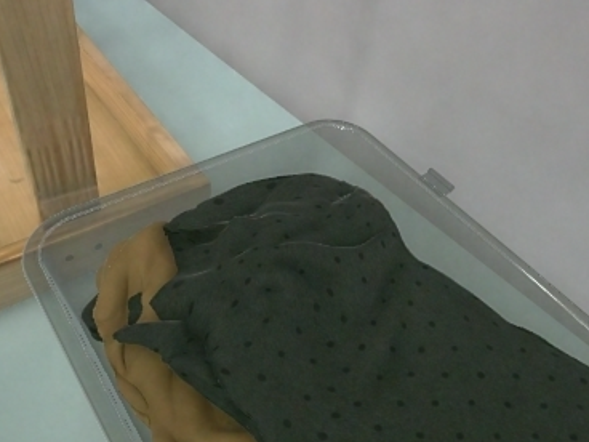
For this image, determine the depth of the spot at column 298, row 373.
A. 0.22 m B. 0.34 m C. 0.51 m
B
So which is further, the spot at column 524, row 415 or the spot at column 0, row 140?
A. the spot at column 524, row 415 B. the spot at column 0, row 140
B
What is the direct line distance between the spot at column 285, row 434 and the spot at column 0, row 140?
A. 3.00 m B. 0.44 m C. 1.59 m D. 0.84 m
B
Measure how far the spot at column 234, row 437 and the spot at column 524, row 415 are from each other.
A. 0.18 m B. 0.09 m C. 0.25 m D. 0.13 m
A
